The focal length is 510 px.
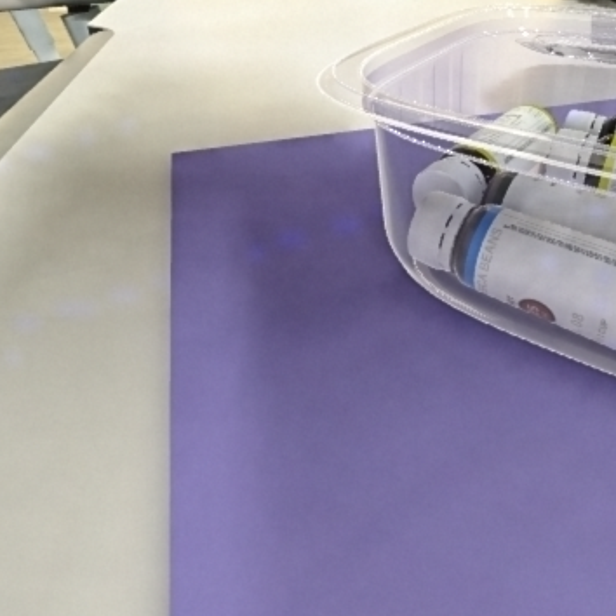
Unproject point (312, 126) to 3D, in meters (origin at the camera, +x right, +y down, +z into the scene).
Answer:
(0.002, -0.099, 0.250)

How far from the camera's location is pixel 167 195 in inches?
7.94

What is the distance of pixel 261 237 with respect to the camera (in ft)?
0.566

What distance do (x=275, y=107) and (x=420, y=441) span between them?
0.713 feet

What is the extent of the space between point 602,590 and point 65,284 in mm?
150

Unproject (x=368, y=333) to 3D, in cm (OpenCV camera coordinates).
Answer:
(1.6, 0.3, 13.8)

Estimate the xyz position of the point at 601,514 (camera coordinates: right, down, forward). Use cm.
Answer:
(5.4, 3.4, 10.2)

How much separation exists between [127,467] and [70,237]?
9.7cm

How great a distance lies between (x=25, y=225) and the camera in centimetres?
19.0

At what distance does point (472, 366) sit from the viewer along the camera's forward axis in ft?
0.421

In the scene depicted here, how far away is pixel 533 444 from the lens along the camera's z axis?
0.370 feet

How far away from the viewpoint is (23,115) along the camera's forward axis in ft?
0.919

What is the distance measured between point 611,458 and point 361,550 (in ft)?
0.176

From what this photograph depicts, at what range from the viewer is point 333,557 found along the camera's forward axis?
0.331ft

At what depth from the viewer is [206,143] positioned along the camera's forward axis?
0.782 feet

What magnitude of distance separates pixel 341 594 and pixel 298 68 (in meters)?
0.318

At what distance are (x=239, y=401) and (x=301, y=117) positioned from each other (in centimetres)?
18.4

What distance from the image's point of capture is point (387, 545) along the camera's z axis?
0.102m
